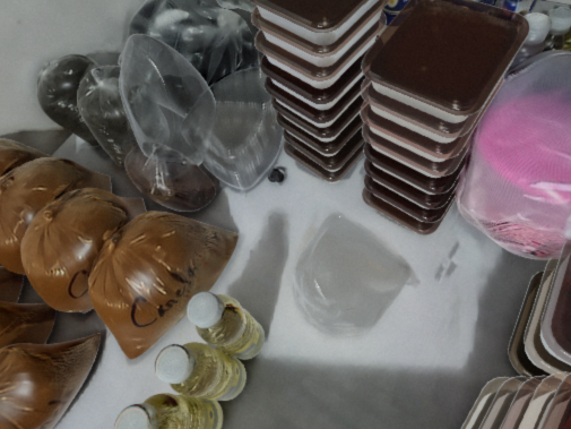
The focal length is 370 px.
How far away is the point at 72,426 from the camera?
1.495 ft

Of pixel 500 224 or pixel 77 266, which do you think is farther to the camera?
pixel 77 266

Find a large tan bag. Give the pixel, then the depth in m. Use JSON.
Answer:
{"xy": [68, 246], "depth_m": 0.432}

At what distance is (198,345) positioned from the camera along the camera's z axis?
13.52 inches

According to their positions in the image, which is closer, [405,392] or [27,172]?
[405,392]

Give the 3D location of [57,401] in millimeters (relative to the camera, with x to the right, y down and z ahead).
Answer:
(-255, 208, 417)

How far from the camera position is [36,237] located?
44.0cm

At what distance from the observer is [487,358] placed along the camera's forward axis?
42.1cm

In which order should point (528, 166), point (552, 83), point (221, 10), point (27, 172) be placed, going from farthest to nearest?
point (221, 10) > point (27, 172) > point (552, 83) > point (528, 166)

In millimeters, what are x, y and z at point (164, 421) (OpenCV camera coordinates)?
(-101, 172, 309)

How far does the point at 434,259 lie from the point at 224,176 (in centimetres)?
32.3

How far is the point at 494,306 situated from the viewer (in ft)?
1.458

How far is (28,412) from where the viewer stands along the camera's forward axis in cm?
40.1

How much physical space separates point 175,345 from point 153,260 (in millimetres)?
131

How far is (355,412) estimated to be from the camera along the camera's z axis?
416 millimetres

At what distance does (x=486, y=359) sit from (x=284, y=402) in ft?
0.783

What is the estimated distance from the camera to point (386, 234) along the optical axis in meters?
0.507

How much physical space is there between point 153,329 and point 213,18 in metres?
0.512
